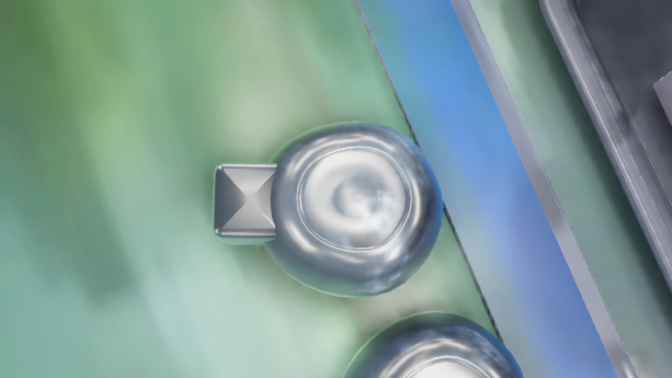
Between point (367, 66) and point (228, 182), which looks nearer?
point (228, 182)

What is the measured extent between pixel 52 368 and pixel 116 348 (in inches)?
1.17

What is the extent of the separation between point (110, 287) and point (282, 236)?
0.307ft

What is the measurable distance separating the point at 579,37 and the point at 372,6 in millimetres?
96

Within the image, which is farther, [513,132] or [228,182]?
[513,132]

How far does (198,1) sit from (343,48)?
0.240 feet

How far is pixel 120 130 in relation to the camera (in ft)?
1.262

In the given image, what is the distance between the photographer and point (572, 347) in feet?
1.207

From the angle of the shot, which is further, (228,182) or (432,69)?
(432,69)

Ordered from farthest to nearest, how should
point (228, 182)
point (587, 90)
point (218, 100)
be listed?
point (218, 100) > point (587, 90) > point (228, 182)

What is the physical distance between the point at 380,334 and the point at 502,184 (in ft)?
0.298

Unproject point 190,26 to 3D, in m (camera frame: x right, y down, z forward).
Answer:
(-0.070, -0.078, 0.393)

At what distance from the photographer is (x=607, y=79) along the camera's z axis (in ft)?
1.263

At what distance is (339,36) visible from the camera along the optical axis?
1.292 feet

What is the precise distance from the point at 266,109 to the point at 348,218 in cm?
8.4

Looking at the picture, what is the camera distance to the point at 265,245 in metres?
0.352

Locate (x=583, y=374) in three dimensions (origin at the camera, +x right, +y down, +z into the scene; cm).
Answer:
(11.0, 8.2, 36.6)

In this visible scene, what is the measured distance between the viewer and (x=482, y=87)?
1.265 ft

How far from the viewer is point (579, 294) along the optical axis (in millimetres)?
372

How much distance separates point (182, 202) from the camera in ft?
1.247

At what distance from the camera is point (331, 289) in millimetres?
350

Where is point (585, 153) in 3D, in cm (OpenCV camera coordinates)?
(11.7, -1.6, 38.4)

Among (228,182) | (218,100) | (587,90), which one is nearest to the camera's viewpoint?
(228,182)
